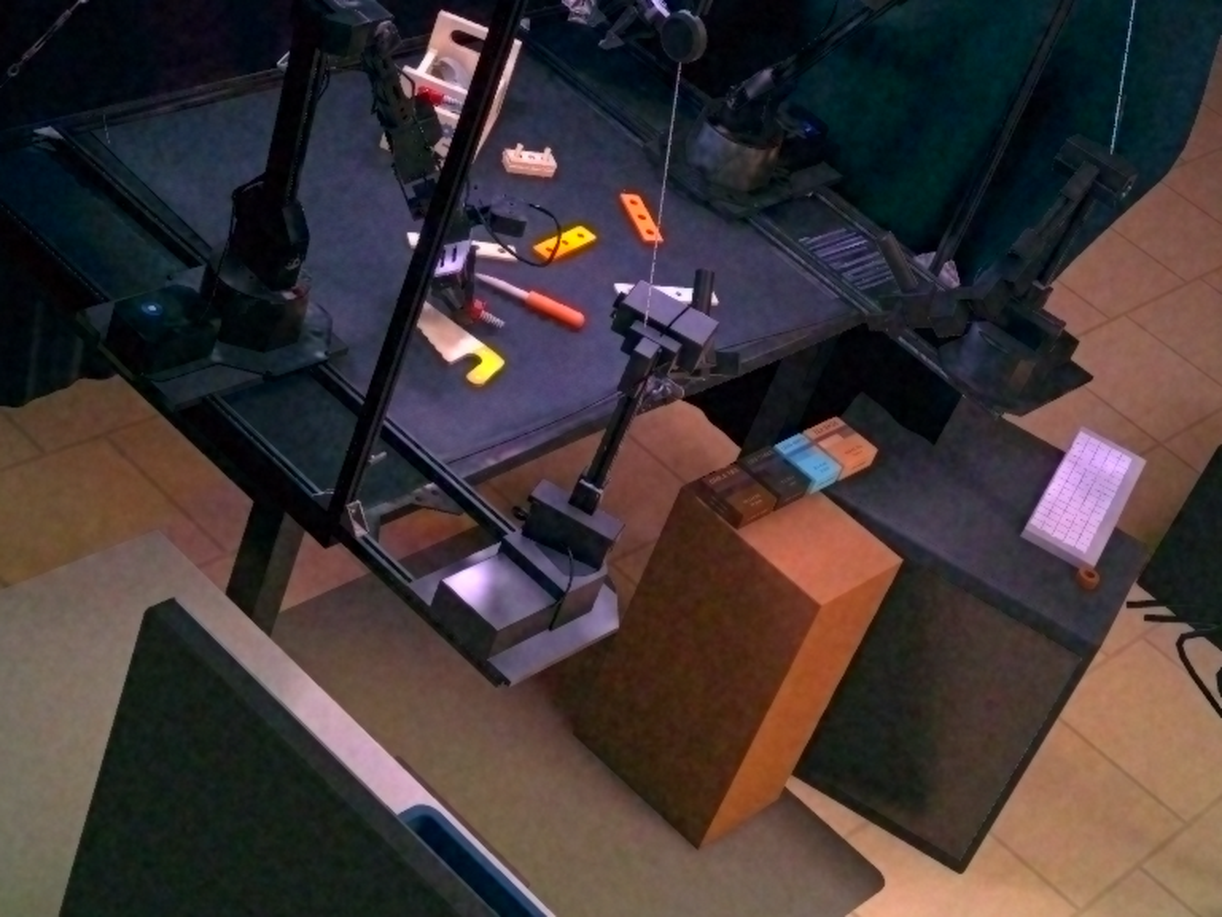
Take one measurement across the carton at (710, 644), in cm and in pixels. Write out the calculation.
Actual size ≈ 33.4 cm
Edge pixels: (630, 602), (827, 706)
Apparent size = √((827 - 630)² + (706 - 602)²) = 223 px
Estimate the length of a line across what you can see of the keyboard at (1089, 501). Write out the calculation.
Actual size ≈ 11.5 cm
Edge pixels: (1050, 481), (1118, 517)
Apparent size = √((1118 - 1050)² + (517 - 481)²) = 77 px
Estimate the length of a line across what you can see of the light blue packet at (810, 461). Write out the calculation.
Actual size ≈ 8.8 cm
Edge pixels: (792, 437), (828, 485)
Apparent size = √((828 - 792)² + (485 - 437)²) = 60 px
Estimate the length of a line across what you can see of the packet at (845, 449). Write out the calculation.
Actual size ≈ 8.9 cm
Edge pixels: (825, 422), (860, 469)
Apparent size = √((860 - 825)² + (469 - 422)²) = 59 px
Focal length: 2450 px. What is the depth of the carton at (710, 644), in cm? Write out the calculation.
Depth = focal length · actual size / apparent size = 2450 · 33.4 / 223 = 367.0 cm
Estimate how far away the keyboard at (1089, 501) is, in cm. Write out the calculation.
Depth = focal length · actual size / apparent size = 2450 · 11.5 / 77 = 365.9 cm
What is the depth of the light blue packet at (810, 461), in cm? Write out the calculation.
Depth = focal length · actual size / apparent size = 2450 · 8.8 / 60 = 359.3 cm
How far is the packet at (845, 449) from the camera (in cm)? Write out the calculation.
Depth = focal length · actual size / apparent size = 2450 · 8.9 / 59 = 369.6 cm
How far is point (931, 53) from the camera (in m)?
3.487
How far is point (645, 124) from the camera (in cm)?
362.5
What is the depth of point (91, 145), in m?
3.144
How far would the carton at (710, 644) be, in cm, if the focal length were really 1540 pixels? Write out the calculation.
Depth = focal length · actual size / apparent size = 1540 · 33.4 / 223 = 230.7 cm
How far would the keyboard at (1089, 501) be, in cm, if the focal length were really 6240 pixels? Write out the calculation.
Depth = focal length · actual size / apparent size = 6240 · 11.5 / 77 = 931.9 cm
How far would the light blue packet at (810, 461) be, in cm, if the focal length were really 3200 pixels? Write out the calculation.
Depth = focal length · actual size / apparent size = 3200 · 8.8 / 60 = 469.3 cm
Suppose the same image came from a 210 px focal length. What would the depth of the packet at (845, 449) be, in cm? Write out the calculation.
Depth = focal length · actual size / apparent size = 210 · 8.9 / 59 = 31.7 cm
